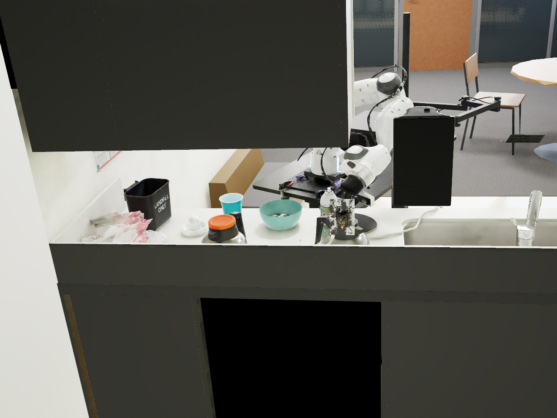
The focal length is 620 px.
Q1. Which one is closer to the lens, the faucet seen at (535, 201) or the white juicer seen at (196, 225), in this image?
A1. faucet

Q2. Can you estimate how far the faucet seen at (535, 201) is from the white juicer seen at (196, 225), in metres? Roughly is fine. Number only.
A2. 1.2

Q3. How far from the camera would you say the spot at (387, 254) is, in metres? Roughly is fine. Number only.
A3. 1.9

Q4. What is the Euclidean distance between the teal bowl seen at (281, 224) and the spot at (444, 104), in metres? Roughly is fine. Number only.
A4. 1.0

